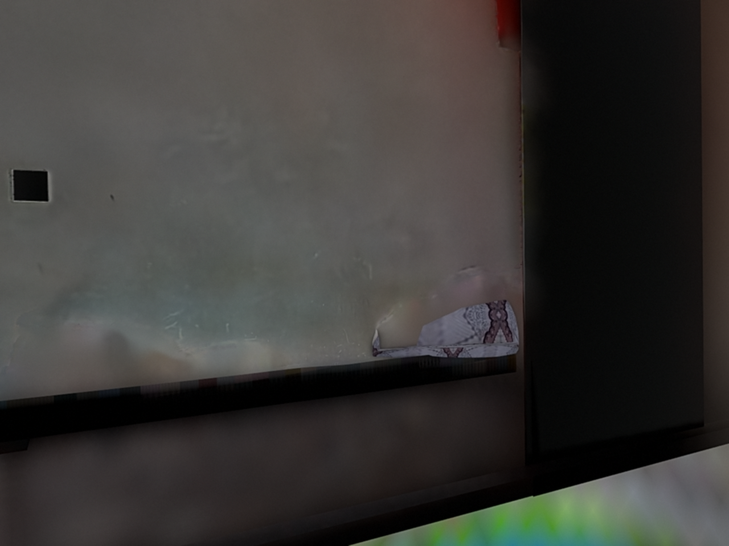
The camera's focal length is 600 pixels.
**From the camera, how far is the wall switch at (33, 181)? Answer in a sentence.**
Measured from the camera, the wall switch at (33, 181) is 1.60 m away.

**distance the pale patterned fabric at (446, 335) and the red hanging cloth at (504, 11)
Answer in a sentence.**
A string stretched from the pale patterned fabric at (446, 335) to the red hanging cloth at (504, 11) would measure 1.29 m.

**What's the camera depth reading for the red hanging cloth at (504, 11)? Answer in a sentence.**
Seen from the camera, the red hanging cloth at (504, 11) lies at a depth of 2.35 m.

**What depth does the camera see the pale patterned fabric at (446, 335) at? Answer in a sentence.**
The depth at the pale patterned fabric at (446, 335) is 2.24 m.

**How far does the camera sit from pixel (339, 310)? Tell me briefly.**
Along the camera's viewing axis, pixel (339, 310) is 2.04 m out.

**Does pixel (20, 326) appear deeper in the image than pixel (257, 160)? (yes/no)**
No.

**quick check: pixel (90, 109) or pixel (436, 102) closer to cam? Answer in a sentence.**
For pixel (90, 109) versus pixel (436, 102), closer to the camera is pixel (90, 109).

